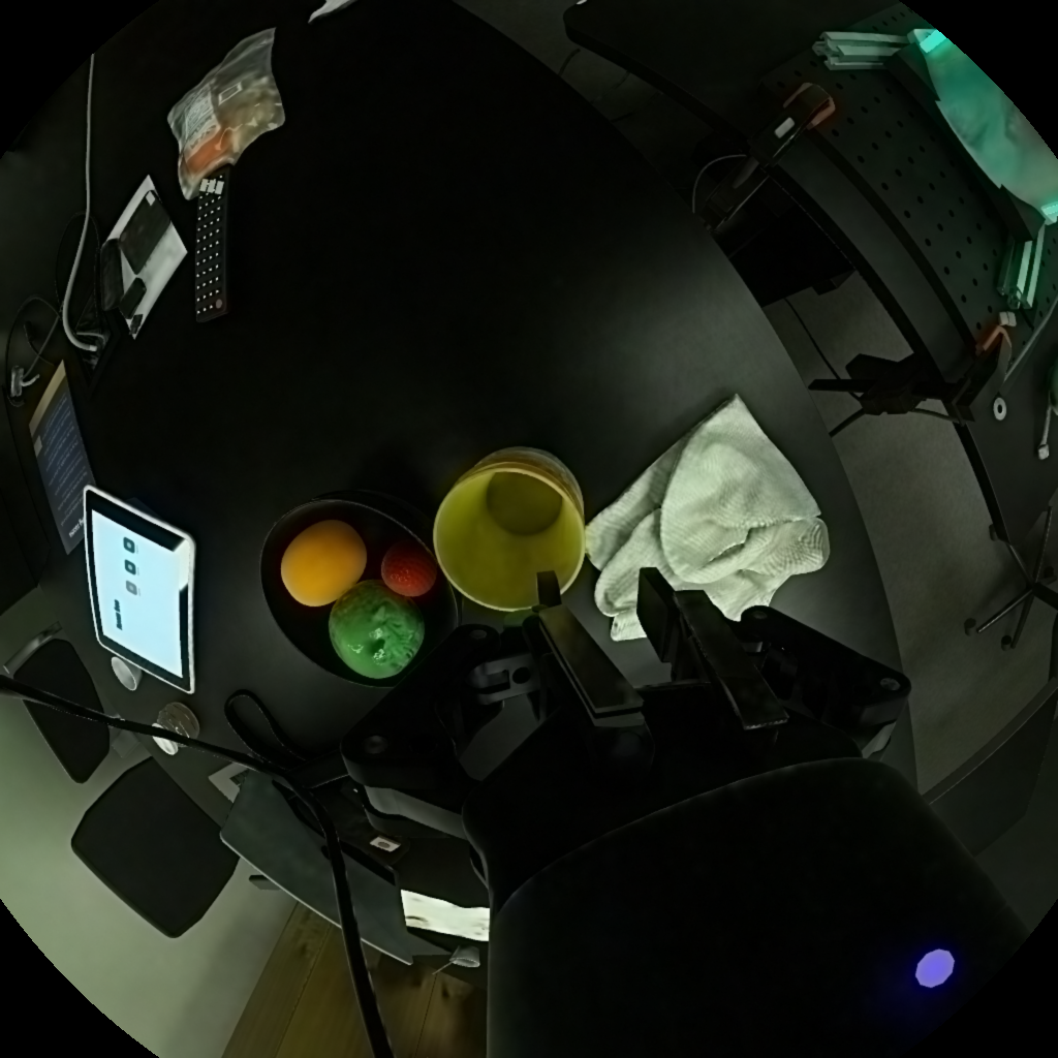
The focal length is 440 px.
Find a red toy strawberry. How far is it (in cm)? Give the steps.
Pixel: (413, 569)
Endpoints: (388, 548), (429, 589)
Span in the image = sqrt((429 - 388)^2 + (589 - 548)^2) = 58 px
True span ≈ 4.5 cm
Distance = focal length * true span / span in the image = 440 * 4.5 / 58 = 34.1 cm
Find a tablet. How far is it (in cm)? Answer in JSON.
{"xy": [162, 557], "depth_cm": 38.6}
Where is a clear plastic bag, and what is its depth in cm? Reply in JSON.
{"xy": [251, 109], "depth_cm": 23.6}
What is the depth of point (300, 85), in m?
0.25
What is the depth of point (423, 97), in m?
0.26
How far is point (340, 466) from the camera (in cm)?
37.0
